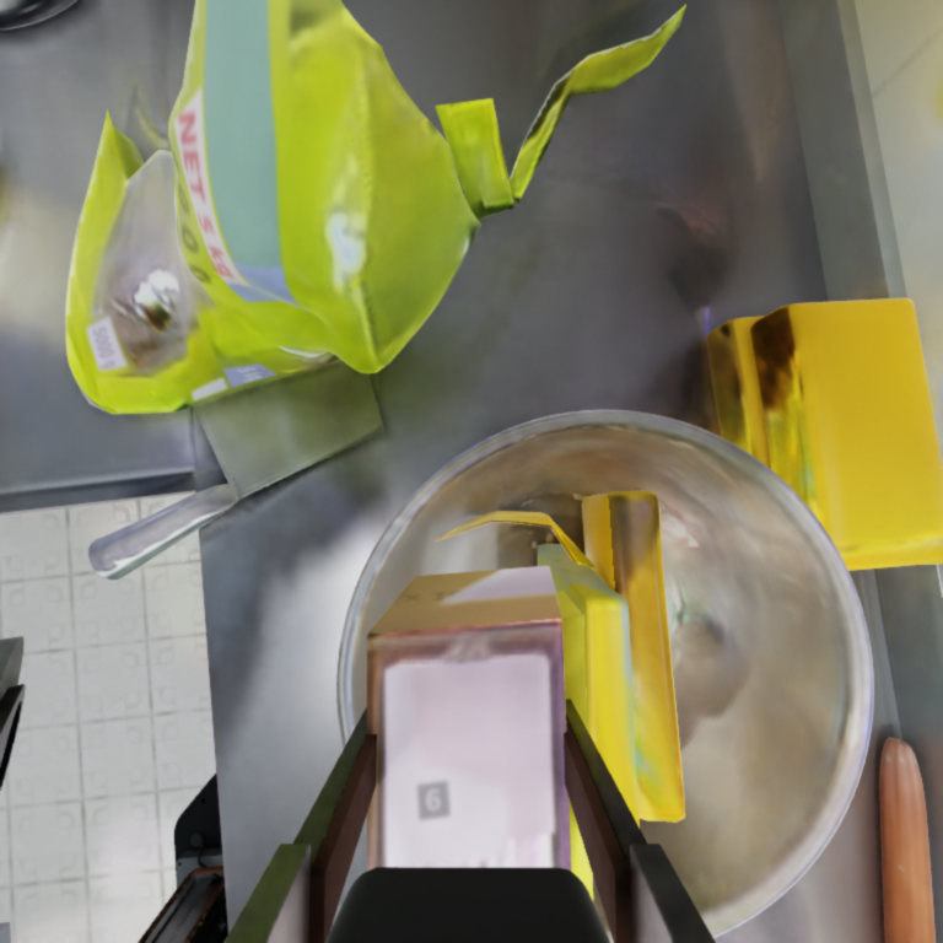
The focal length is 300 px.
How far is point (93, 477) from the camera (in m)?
0.273
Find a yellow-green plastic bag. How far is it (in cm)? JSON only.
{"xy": [325, 170], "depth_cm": 11.6}
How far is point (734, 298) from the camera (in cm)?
27.8
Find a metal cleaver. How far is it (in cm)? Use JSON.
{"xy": [247, 421], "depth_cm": 27.1}
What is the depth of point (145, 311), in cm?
22.8
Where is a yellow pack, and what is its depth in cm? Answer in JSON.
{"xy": [617, 524], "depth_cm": 18.1}
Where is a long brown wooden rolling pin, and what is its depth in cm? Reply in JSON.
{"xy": [903, 920], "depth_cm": 23.8}
